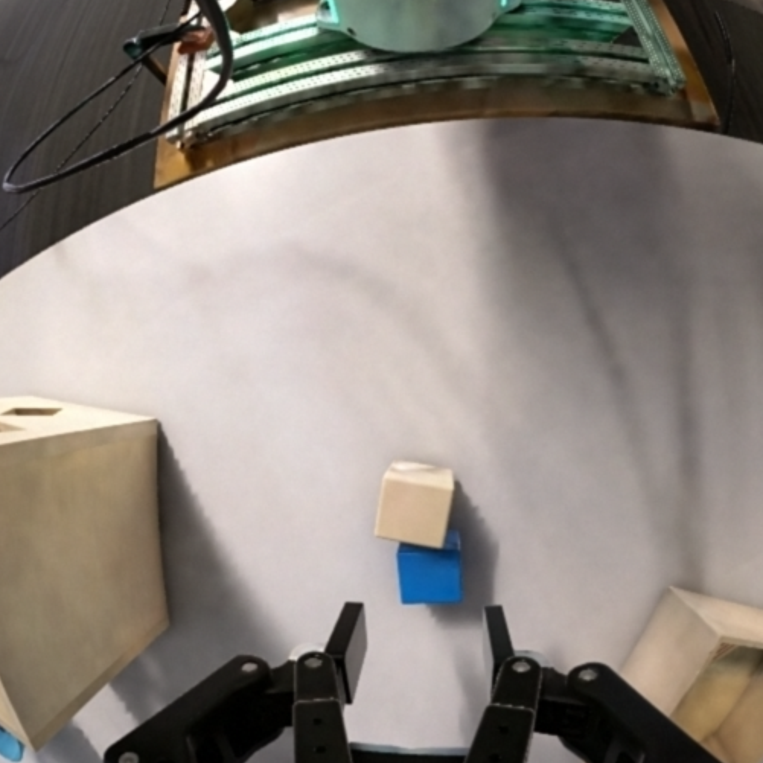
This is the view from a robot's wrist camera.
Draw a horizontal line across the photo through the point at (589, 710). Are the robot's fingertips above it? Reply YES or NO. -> YES
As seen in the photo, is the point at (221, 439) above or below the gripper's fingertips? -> above
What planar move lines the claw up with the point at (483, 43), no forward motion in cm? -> 4.2 right and 40.2 up
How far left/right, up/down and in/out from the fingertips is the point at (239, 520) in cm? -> 10.7 left, 1.8 up and 6.5 forward
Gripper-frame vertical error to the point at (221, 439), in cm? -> 6.4 up
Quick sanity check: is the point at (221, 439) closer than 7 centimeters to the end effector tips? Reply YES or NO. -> NO
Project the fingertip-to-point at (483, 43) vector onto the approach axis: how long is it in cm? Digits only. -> 15.5
